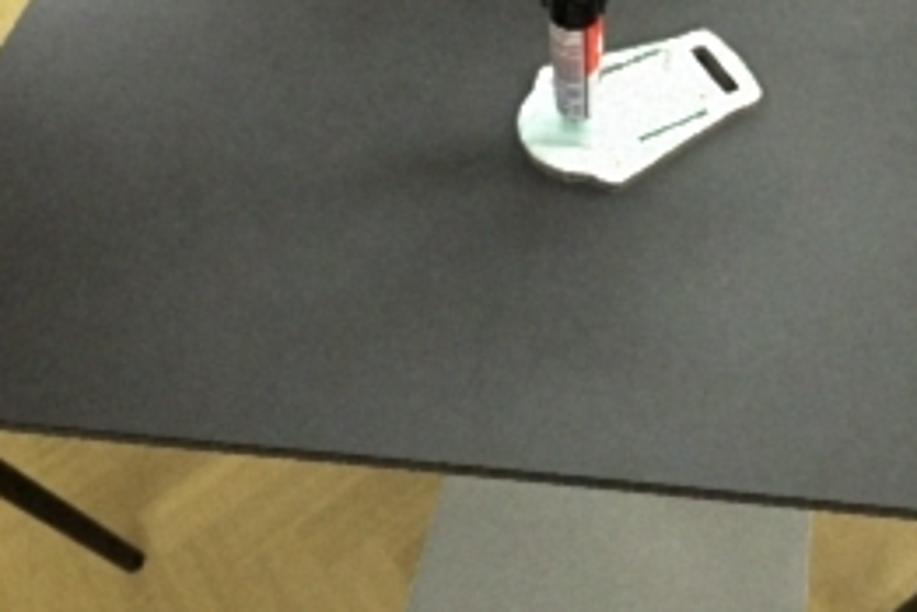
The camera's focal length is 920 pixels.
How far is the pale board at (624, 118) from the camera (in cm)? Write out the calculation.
Actual size ≈ 28.5 cm
Edge pixels: (522, 143), (758, 87)
Size in pixels = √((758 − 522)² + (143 − 87)²) = 243 px
Depth = focal length × actual size ÷ size in pixels = 920 × 28.5 ÷ 243 = 107.9 cm
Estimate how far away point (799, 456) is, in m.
0.840
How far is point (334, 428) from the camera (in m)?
0.874
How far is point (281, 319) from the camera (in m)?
0.944
